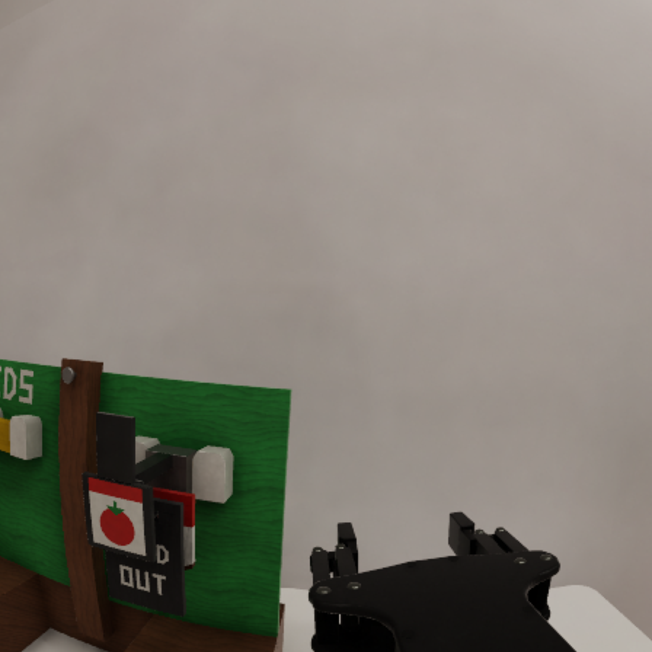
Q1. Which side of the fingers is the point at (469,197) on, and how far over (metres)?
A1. Roughly 0.142 m right for the point at (469,197).

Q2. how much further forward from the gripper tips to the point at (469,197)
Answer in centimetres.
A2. 23.1 cm from the fingertips.

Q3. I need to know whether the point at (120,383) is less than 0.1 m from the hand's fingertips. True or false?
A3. False.

